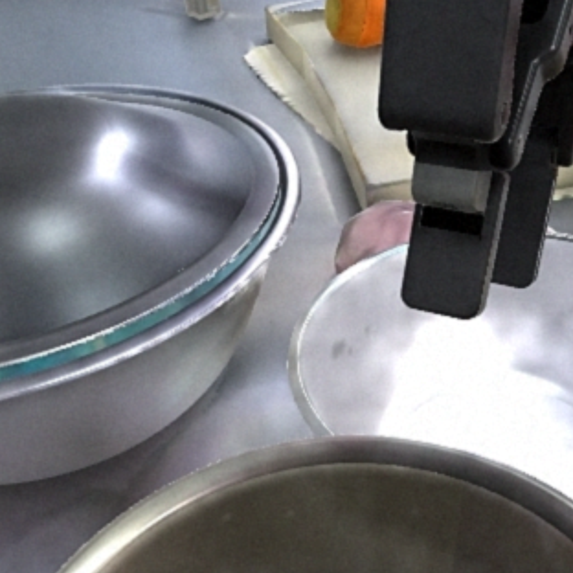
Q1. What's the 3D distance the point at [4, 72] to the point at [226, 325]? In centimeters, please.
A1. approx 70.5 cm

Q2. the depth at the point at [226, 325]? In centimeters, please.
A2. It's about 46.8 cm away.

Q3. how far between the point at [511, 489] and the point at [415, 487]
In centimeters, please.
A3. Roughly 3.8 cm in a straight line.

